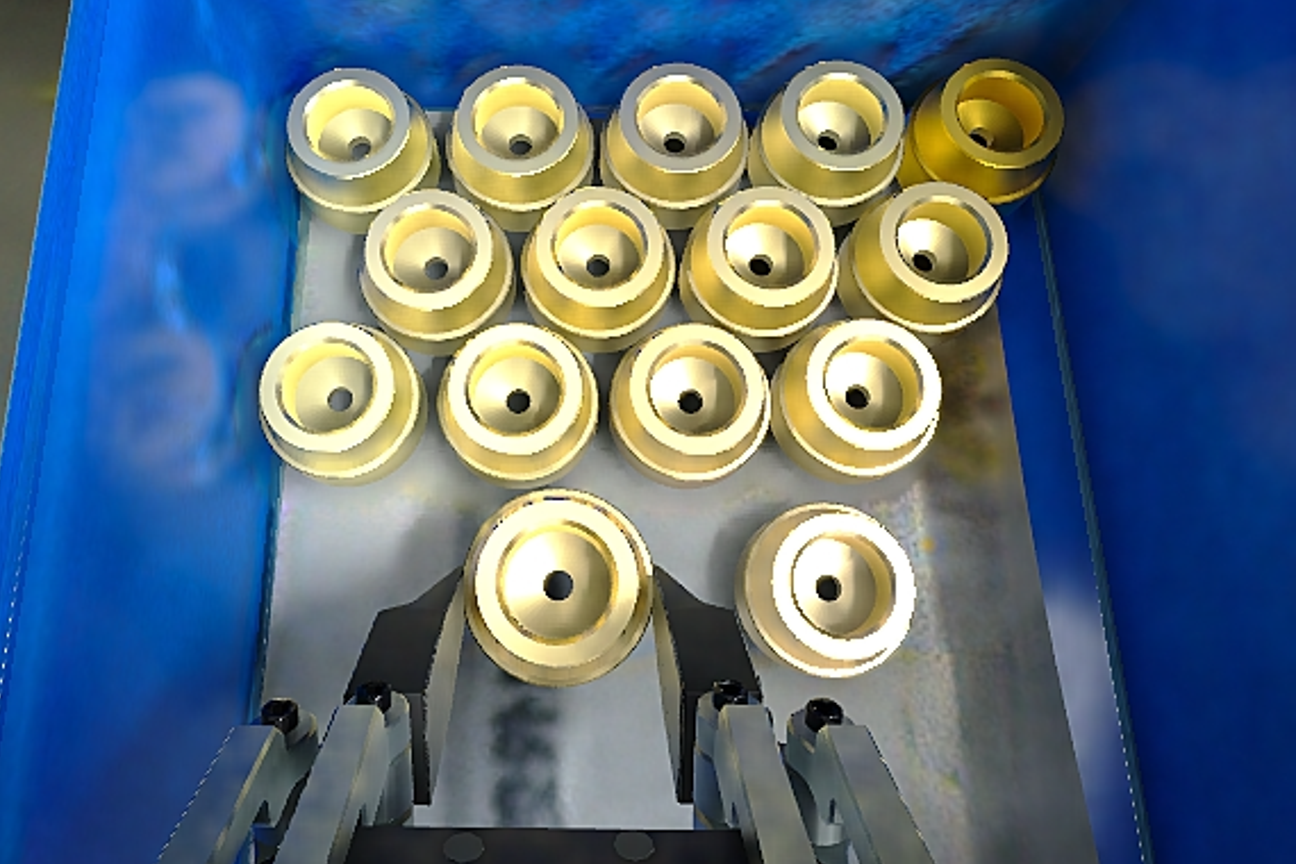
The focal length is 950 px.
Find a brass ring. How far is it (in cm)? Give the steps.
Pixel: (514, 624)
Edge pixels: (557, 488), (557, 686)
Span in pixels = 686 - 488 = 198 px
Actual span ≈ 4.0 cm
Distance = focal length × actual span / span in pixels = 950 × 4.0 / 198 = 19.2 cm
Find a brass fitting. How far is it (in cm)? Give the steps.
Pixel: (756, 219)
Edge pixels: (692, 229), (829, 300)
Span in pixels = √((829 - 692)² + (300 - 229)²) = 154 px
Actual span ≈ 4.0 cm
Distance = focal length × actual span / span in pixels = 950 × 4.0 / 154 = 24.7 cm
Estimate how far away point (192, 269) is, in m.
0.204
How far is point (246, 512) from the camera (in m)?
0.231
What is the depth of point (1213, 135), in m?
0.201
